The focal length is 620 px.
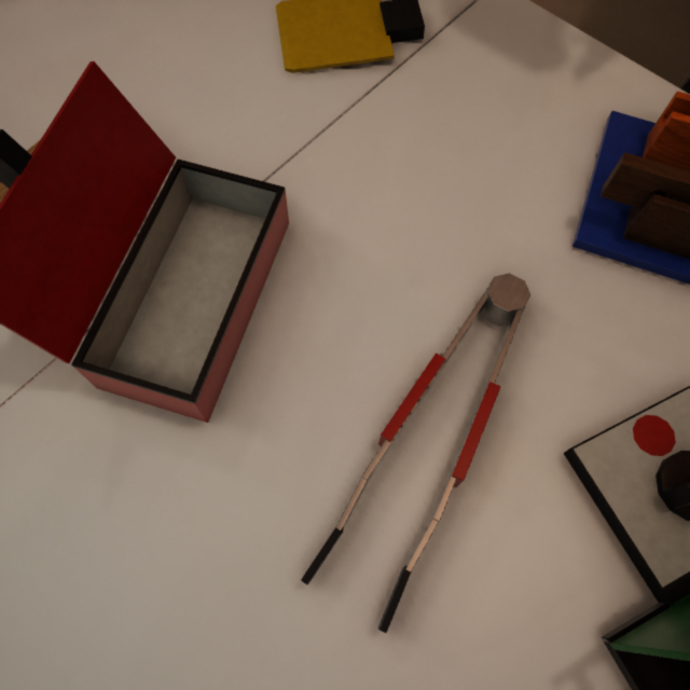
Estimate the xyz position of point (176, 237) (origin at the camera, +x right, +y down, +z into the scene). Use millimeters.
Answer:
(-90, -57, 330)

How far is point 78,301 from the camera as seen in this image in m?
0.271

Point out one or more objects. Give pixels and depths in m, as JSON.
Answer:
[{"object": "red box", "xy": [191, 301], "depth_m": 0.316}, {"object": "brown board", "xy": [634, 191], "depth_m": 0.305}]

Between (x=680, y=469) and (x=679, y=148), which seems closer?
(x=680, y=469)

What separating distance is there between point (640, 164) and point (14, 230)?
0.278 metres

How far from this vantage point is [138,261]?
29.8 cm

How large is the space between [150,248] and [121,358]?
0.184 feet

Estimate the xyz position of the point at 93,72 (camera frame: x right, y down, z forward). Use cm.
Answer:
(-10.9, -11.8, 26.8)

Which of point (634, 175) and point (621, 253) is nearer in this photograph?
point (634, 175)

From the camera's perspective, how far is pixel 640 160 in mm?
294

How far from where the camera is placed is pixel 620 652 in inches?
9.82

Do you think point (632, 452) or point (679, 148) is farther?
point (679, 148)

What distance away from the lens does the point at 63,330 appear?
0.871 feet

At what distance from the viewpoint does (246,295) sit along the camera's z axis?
296 millimetres

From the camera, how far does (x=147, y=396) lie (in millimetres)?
281

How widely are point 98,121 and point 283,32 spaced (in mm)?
169

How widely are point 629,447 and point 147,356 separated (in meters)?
0.231

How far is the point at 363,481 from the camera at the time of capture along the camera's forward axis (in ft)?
0.883
